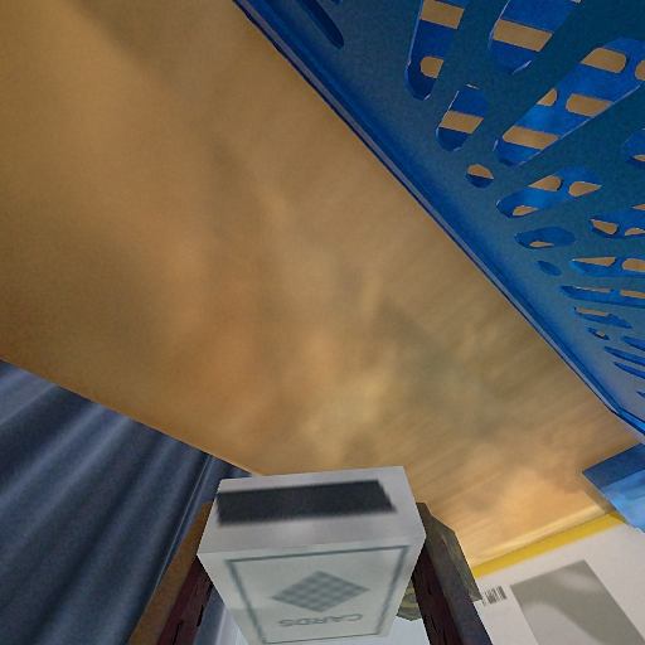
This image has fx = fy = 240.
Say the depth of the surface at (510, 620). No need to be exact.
8 inches.

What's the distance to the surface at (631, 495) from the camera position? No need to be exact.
6 inches.

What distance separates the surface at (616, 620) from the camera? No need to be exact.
6 inches.

